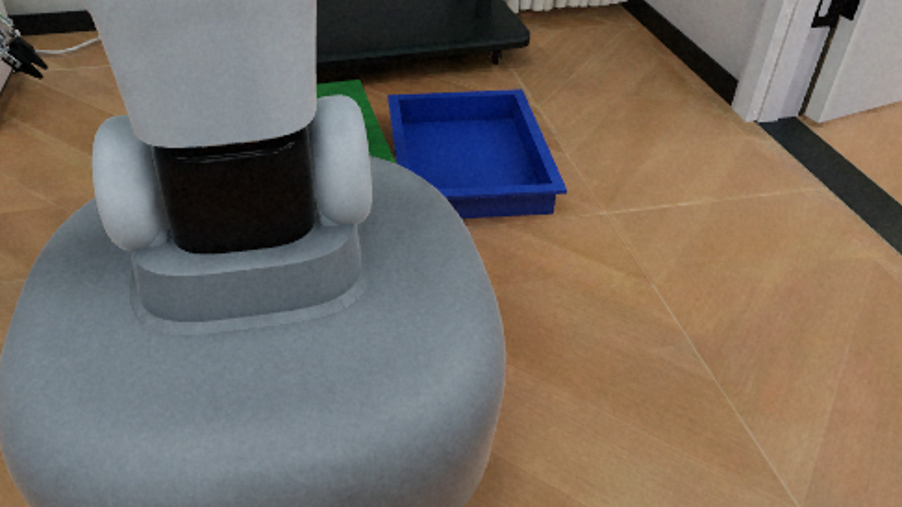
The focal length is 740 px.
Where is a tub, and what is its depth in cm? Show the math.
Position in the image: (489, 150)
Endpoints: (396, 158), (549, 151)
Apparent size = √((549 − 396)² + (158 − 151)²) = 153 px
True size ≈ 29.6 cm
Distance = focal length × true size / apparent size = 740 × 29.6 / 153 = 143.2 cm
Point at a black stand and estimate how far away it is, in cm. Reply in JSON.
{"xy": [356, 32], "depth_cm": 180.7}
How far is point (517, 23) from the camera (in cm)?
183.8
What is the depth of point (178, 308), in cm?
75.3
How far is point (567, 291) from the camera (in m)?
1.202
